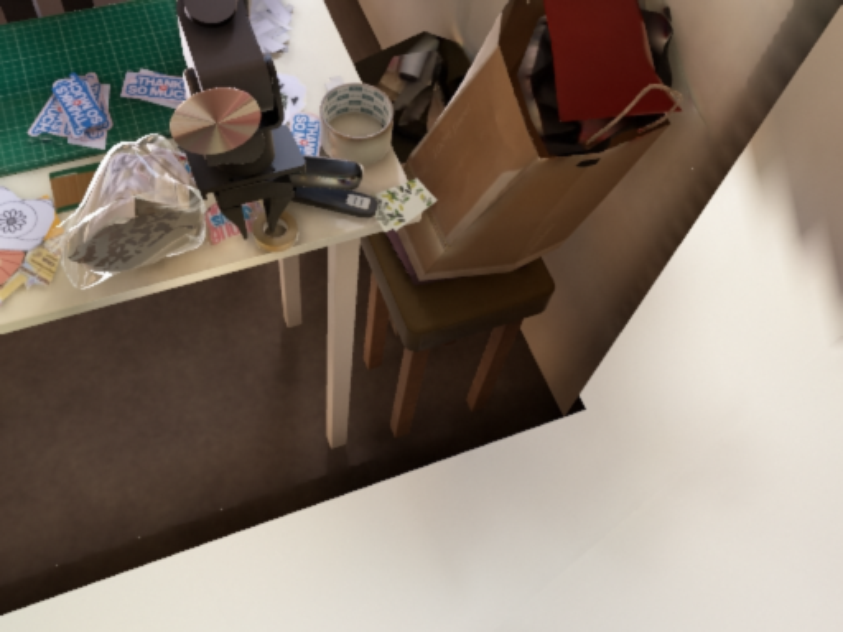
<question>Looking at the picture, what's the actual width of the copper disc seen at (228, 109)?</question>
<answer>approximately 7.1 centimeters</answer>
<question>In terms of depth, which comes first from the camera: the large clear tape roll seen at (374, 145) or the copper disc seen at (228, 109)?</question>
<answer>the copper disc</answer>
